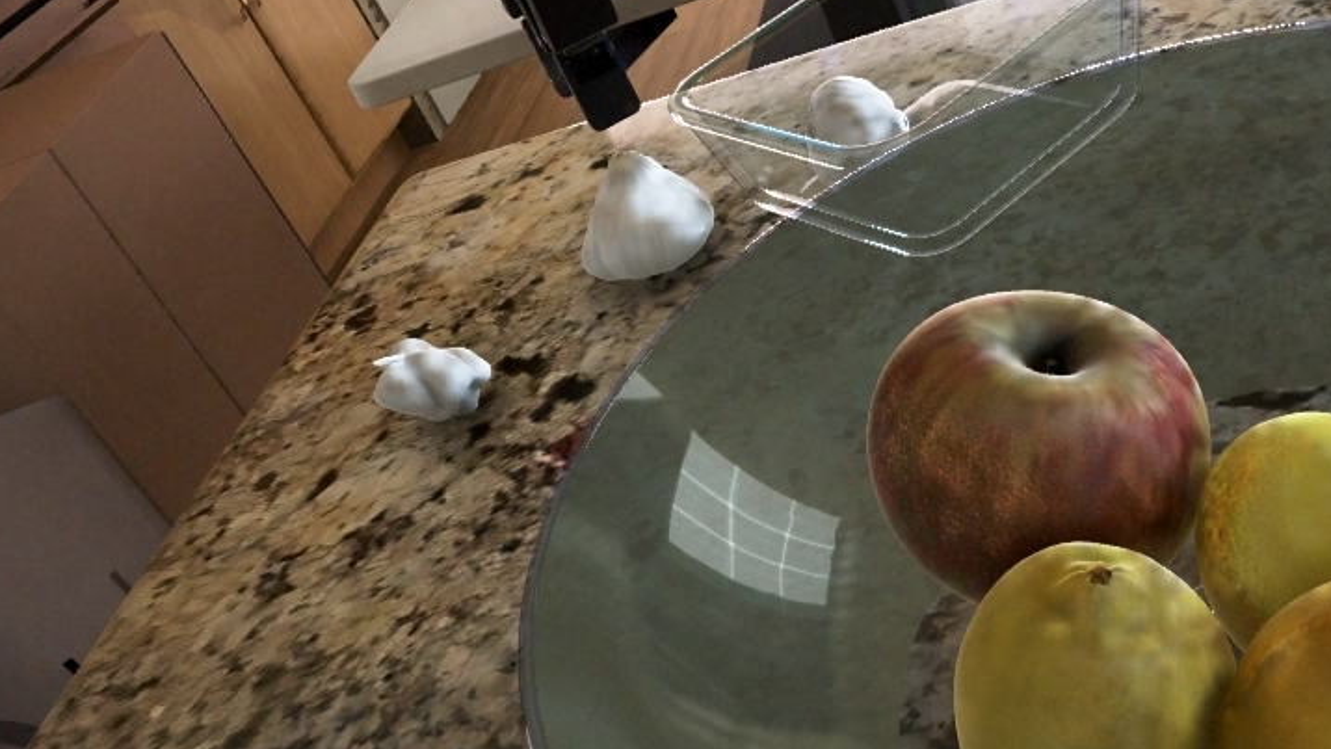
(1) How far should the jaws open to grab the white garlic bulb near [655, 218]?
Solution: 5.0 cm.
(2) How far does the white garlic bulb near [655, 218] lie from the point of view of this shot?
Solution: 62.1 cm.
